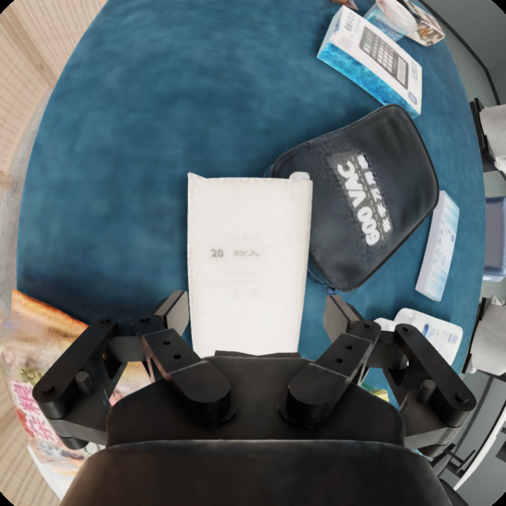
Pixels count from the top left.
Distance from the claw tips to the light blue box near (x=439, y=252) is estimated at 260 mm.
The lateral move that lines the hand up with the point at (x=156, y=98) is 87 mm to the left.
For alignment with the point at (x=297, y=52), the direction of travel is right.
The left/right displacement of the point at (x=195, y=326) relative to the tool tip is 42 mm to the left.
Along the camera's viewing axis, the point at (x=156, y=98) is 169 mm out.
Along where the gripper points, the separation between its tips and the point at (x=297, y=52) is 105 mm.
